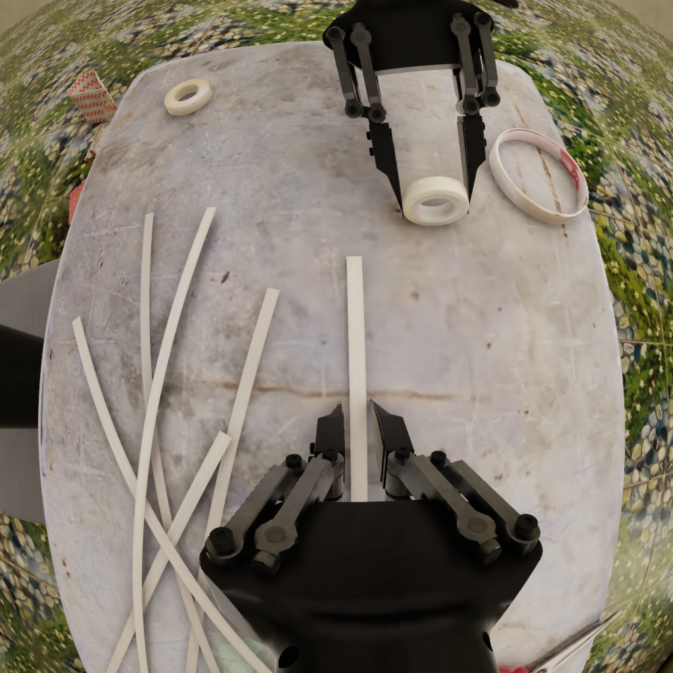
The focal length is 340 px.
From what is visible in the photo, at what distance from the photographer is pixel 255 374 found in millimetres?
185

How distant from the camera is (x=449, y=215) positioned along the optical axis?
194 millimetres

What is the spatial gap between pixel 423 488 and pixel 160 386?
0.148 m

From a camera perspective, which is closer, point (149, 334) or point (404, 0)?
point (404, 0)

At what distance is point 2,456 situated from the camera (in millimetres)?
380

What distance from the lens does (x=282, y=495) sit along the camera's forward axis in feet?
0.321

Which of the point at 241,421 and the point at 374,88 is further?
the point at 241,421

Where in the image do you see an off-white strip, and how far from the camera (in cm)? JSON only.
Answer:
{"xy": [137, 545], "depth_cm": 15.4}

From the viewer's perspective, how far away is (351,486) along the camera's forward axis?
17.3cm

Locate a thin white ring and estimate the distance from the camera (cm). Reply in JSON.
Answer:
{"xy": [562, 218], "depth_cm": 20.1}

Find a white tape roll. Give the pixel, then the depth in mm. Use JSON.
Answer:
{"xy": [413, 202], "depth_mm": 181}

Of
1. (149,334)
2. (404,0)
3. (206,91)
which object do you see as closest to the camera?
(404,0)

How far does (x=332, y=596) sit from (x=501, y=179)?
258 mm

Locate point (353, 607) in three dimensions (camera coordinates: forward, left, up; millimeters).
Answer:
(58, -4, -59)

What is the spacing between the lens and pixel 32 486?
37.3 cm

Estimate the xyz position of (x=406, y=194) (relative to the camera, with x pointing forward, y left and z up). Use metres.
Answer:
(0.182, -0.040, 0.082)

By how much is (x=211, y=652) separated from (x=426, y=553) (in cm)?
19.5

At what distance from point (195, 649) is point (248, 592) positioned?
187mm

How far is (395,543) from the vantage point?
0.078 m

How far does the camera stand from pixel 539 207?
198mm
